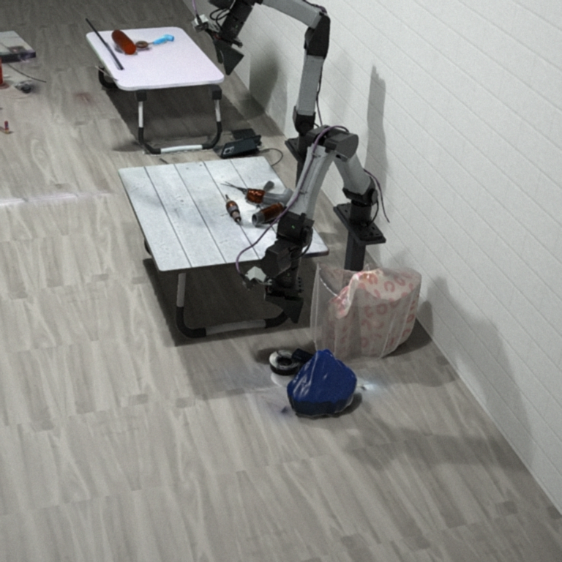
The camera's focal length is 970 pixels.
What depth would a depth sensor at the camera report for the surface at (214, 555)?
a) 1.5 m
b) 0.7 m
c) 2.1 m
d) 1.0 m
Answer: c
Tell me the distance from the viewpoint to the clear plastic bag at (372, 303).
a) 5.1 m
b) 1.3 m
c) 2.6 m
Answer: c
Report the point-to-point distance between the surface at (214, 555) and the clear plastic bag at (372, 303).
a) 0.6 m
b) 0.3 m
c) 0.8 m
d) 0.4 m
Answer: c
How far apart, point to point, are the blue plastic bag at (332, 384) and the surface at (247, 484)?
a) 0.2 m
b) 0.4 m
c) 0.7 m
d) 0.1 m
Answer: b
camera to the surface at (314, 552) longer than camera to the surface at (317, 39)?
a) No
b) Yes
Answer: a
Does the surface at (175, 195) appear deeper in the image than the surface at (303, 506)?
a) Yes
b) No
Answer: a
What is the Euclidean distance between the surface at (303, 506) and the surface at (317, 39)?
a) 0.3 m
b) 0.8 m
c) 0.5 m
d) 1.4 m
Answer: d
